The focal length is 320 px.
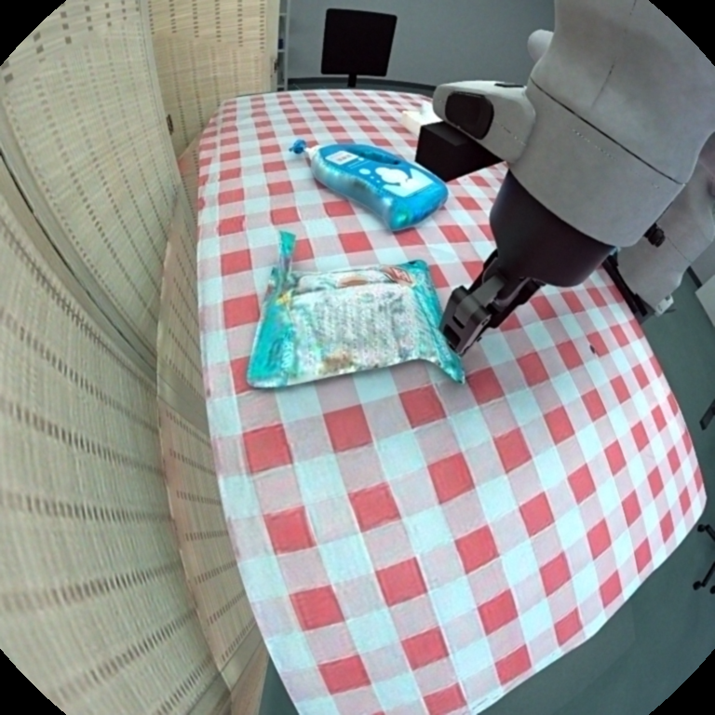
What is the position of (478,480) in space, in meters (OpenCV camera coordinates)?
(0.121, 0.124, 0.287)

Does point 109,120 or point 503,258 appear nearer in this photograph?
point 503,258

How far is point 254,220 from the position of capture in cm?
41.8

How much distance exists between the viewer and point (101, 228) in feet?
0.95

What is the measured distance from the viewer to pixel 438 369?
1.116 feet

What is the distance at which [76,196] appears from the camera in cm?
22.6

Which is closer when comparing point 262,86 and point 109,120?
point 109,120

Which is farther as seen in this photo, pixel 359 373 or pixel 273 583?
pixel 359 373

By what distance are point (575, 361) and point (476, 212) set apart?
304 millimetres

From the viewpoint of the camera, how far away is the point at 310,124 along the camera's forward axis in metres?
0.60

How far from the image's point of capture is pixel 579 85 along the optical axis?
2.49 inches

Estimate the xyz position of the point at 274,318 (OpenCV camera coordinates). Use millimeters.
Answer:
(-88, -41, 327)

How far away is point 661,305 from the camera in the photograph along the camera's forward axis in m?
0.46

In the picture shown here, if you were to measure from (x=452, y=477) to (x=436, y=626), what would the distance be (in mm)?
153

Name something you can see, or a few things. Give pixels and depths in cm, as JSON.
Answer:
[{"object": "blue detergent bottle", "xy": [415, 188], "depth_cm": 42.4}, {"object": "office chair", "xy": [354, 49], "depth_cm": 122.5}]

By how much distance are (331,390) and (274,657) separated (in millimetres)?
273

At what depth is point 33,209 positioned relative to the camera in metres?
0.16

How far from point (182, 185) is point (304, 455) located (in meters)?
0.68
